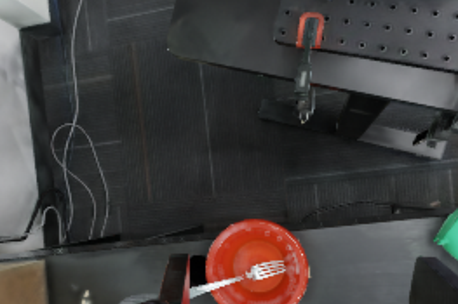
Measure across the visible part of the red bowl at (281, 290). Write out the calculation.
Physical size ≈ 17.3 cm
Opposite edges: (205, 270), (307, 270)
Size in the image = 307 - 205 = 102 px
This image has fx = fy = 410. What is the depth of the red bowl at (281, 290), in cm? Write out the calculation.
Depth = focal length * physical size / size in the image = 410 * 17.3 / 102 = 69.5 cm
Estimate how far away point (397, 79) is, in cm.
52.5
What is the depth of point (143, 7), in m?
1.550
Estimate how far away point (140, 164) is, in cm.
157.0
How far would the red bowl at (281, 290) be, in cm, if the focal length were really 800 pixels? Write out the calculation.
Depth = focal length * physical size / size in the image = 800 * 17.3 / 102 = 135.7 cm
